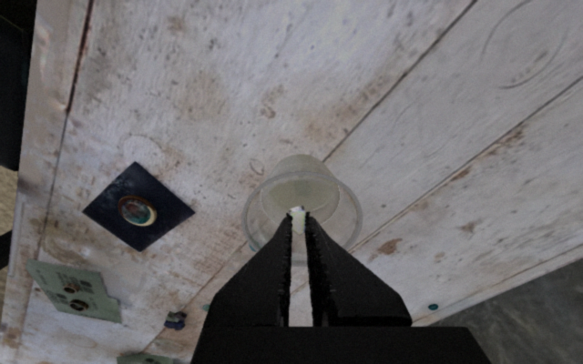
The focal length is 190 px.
deeper object, the spot at pixel 240,318 vs the flat green sandpaper sheet near 43,276	The flat green sandpaper sheet near 43,276.
nearest pick (the dark multicolour oval stone near 139,209, the white stone near 296,224)	The white stone.
the spot at pixel 14,125 depth	36 centimetres.
depth of the spot at pixel 142,363	42 centimetres.
the spot at pixel 151,189/the spot at pixel 59,267 farther from lens	The spot at pixel 59,267.
the spot at pixel 23,57 observed depth	31 centimetres.
the spot at pixel 0,0 distance from viewpoint	34 centimetres.
